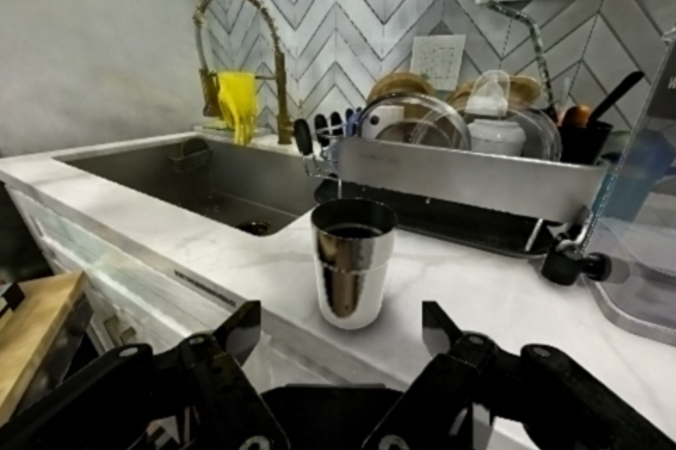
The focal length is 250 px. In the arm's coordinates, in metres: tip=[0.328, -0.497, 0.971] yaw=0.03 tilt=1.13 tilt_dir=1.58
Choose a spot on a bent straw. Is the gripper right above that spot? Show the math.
Bent straw: at (497, 6)
Spot straight below the gripper: below the picture
Gap right in the picture ≈ 0.168 m
Gap up in the picture ≈ 0.250 m
Picture right, in the arm's axes = (cos(yaw), sin(yaw)) = (cos(0.03), sin(0.03)) = (1.000, 0.030)
Picture up, in the arm's axes = (-sin(yaw), cos(yaw)) = (-0.030, 1.000)
Move = gap right × picture right + gap up × picture up = 0.168 × (1.000, 0.030) + 0.250 × (-0.030, 1.000) = (0.161, 0.255) m
Target = tip + move = (0.328, -0.497) + (0.161, 0.255) = (0.489, -0.242) m
Length of the move = √(0.161² + 0.255²) = 0.302 m
Lined up (within 0.02 m)? 0.302 ≥ 0.02, so no
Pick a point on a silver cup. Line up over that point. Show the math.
Silver cup: at (342, 248)
Spot straight below the gripper: below the picture
Gap right in the picture ≈ -0.001 m
Gap up in the picture ≈ 0.037 m
Picture right, in the arm's axes = (cos(yaw), sin(yaw)) = (cos(0.03), sin(0.03)) = (1.000, 0.030)
Picture up, in the arm's axes = (-sin(yaw), cos(yaw)) = (-0.030, 1.000)
Move = gap right × picture right + gap up × picture up = -0.001 × (1.000, 0.030) + 0.037 × (-0.030, 1.000) = (-0.002, 0.037) m
Target = tip + move = (0.328, -0.497) + (-0.002, 0.037) = (0.326, -0.460) m
Length of the move = √((-0.002)² + 0.037²) = 0.037 m
Lined up already (within 0.02 m)? 0.037 ≥ 0.02, so no
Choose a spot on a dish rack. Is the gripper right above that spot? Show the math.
Dish rack: at (453, 212)
Spot straight below the gripper: below the picture
Gap right in the picture ≈ 0.177 m
Gap up in the picture ≈ 0.259 m
Picture right, in the arm's axes = (cos(yaw), sin(yaw)) = (cos(0.03), sin(0.03)) = (1.000, 0.030)
Picture up, in the arm's axes = (-sin(yaw), cos(yaw)) = (-0.030, 1.000)
Move = gap right × picture right + gap up × picture up = 0.177 × (1.000, 0.030) + 0.259 × (-0.030, 1.000) = (0.169, 0.264) m
Target = tip + move = (0.328, -0.497) + (0.169, 0.264) = (0.497, -0.233) m
Length of the move = √(0.169² + 0.264²) = 0.313 m
Lined up (within 0.02 m)? 0.313 ≥ 0.02, so no
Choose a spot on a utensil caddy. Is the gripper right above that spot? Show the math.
Utensil caddy: at (579, 146)
Spot straight below the gripper: below the picture
Gap right in the picture ≈ 0.230 m
Gap up in the picture ≈ 0.141 m
Picture right, in the arm's axes = (cos(yaw), sin(yaw)) = (cos(0.03), sin(0.03)) = (1.000, 0.030)
Picture up, in the arm's axes = (-sin(yaw), cos(yaw)) = (-0.030, 1.000)
Move = gap right × picture right + gap up × picture up = 0.230 × (1.000, 0.030) + 0.141 × (-0.030, 1.000) = (0.226, 0.148) m
Target = tip + move = (0.328, -0.497) + (0.226, 0.148) = (0.554, -0.349) m
Length of the move = √(0.226² + 0.148²) = 0.270 m
Lined up (within 0.02 m)? 0.270 ≥ 0.02, so no
